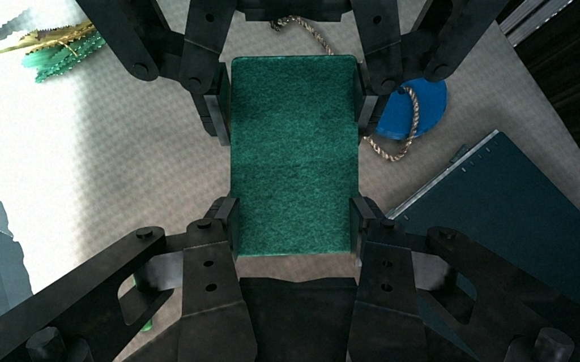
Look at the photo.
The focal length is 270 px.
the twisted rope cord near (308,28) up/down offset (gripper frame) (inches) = up 5
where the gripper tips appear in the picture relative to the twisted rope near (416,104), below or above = below
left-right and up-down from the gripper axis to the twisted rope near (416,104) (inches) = right 5, then up 2
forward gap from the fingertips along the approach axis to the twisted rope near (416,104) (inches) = 7
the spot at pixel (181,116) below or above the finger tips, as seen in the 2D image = above
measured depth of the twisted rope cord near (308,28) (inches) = 13
